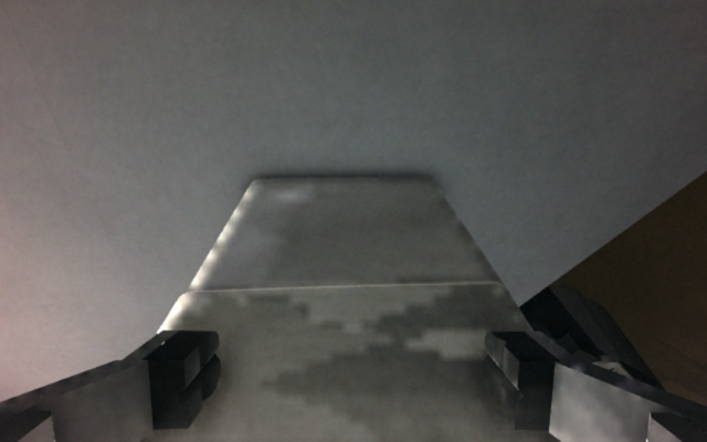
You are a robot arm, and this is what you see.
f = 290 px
Question for the scene: gripper goes 300 mm ahead in its facing direction — is pixel (1, 123) still beyond it? Answer in JSON.
Answer:
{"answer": false}
Should the hand be moved left or right to match up with pixel (1, 123)? Answer in JSON.
Answer:
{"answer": "left"}
Give the fingertip-relative position of pixel (668, 58), gripper frame. I need it in millimeters. Answer in JSON. Positive means right and down and forward.
Answer:
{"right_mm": 206, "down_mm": -133, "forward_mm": 115}
Could you estimate how far pixel (383, 338) is from the camera in millimeters? Answer in JSON.
Answer:
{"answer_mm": 103}
Right or left: which way to slide the gripper toward pixel (383, 338)? Answer in JSON.
Answer:
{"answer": "right"}
